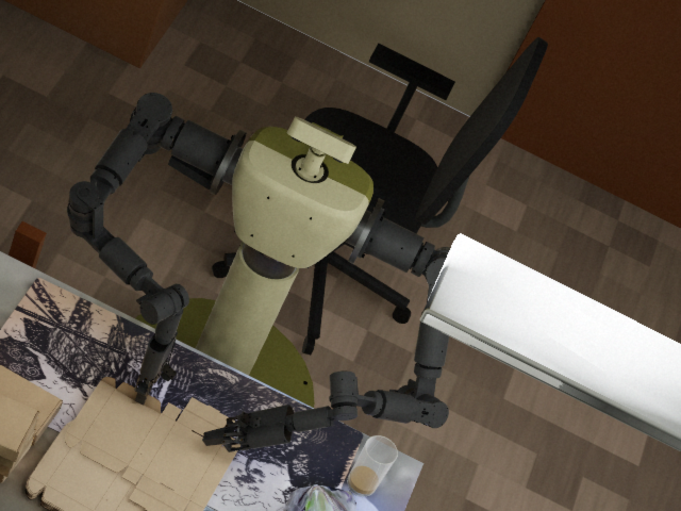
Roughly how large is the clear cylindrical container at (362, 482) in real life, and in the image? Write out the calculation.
Physical span ≈ 16.2 cm
Edges: (357, 495), (387, 438)
Span in pixels = sqrt((387 - 357)^2 + (495 - 438)^2) = 64 px
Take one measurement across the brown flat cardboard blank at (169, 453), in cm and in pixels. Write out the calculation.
Physical span ≈ 36.4 cm
Edges: (85, 404), (219, 482)
Span in pixels = sqrt((219 - 85)^2 + (482 - 404)^2) = 155 px
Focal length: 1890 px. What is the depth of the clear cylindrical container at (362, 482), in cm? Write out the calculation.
Depth = focal length * physical span / span in pixels = 1890 * 16.2 / 64 = 478.4 cm
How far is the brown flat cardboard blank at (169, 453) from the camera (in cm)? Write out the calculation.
Depth = focal length * physical span / span in pixels = 1890 * 36.4 / 155 = 443.8 cm
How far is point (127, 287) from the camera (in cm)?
568.7
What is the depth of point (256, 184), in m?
4.35
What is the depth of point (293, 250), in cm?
444.6
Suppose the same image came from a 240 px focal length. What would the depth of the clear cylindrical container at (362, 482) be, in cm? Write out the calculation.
Depth = focal length * physical span / span in pixels = 240 * 16.2 / 64 = 60.8 cm
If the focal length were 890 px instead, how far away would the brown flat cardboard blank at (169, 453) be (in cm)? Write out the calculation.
Depth = focal length * physical span / span in pixels = 890 * 36.4 / 155 = 209.0 cm
